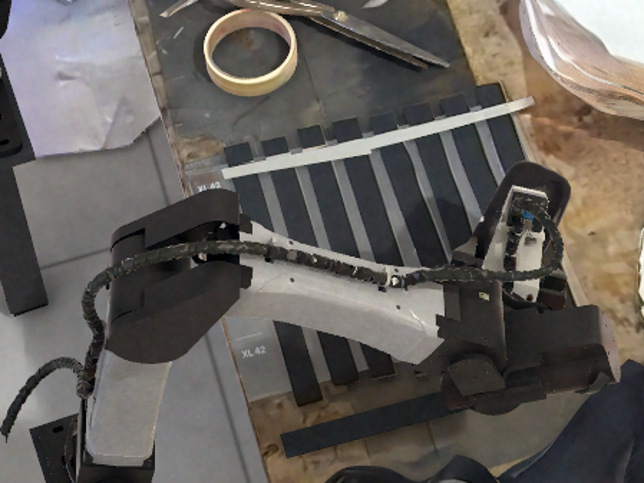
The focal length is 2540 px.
How distant is the wide beige tape roll near [218, 29] from the surface at [373, 93]? -> ~0.6ft
How far is the wide beige tape roll near [218, 29] from where the picture was taken? -> I'd say 8.2ft.
Tell me how far into the scene the surface at [385, 455] sits, measured from the camera. -> 7.5ft from the camera.
Tell me how far into the scene the surface at [601, 238] sits, measured from the camera. -> About 7.8ft from the camera.
Next, the distance between the surface at [601, 238] and the surface at [339, 371]. -> My estimate is 0.9ft.
Report the point-to-point distance between the surface at [385, 455] and the surface at [583, 82]. -> About 1.3ft apart.
Along the viewing direction, how far away is the surface at [573, 275]? -> Roughly 7.7ft.
